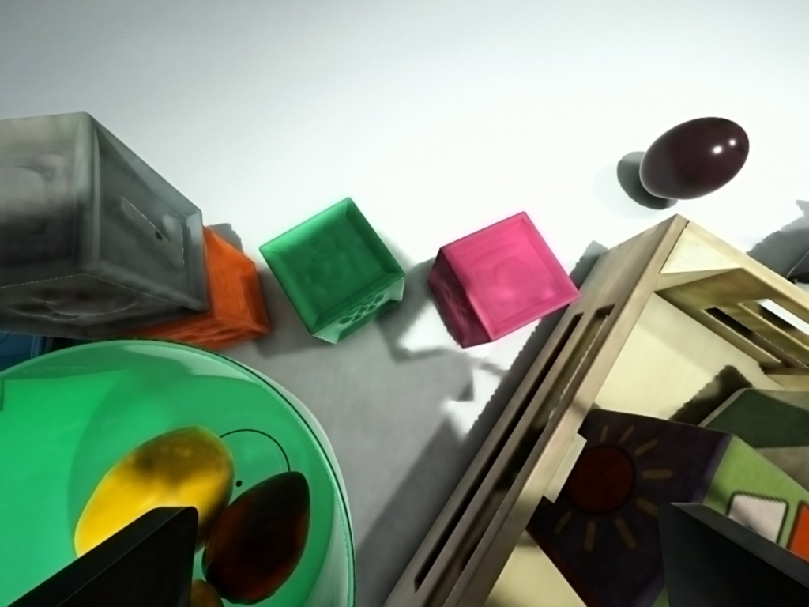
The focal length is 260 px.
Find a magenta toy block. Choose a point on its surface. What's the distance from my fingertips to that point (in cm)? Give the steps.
Where the fingertips would meet: at (424, 519), depth ≈ 5.6 cm
Magenta toy block: at (509, 262), depth ≈ 13.3 cm
Forward = object depth - fingertip depth = 13.3 - 5.6 = 7.7 cm
Right of the fingertips ≈ 5.0 cm
Down from the fingertips ≈ -6.9 cm
Distance = √(forward² + right² + down²) = √(7.7² + 5.0² + (-6.9)²) = 11.5 cm
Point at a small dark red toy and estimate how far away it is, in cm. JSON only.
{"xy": [703, 147], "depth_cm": 16.3}
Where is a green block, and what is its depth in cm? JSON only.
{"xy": [336, 258], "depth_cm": 13.2}
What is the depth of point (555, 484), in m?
0.110
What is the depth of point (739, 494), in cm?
8.6
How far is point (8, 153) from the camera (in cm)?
7.8
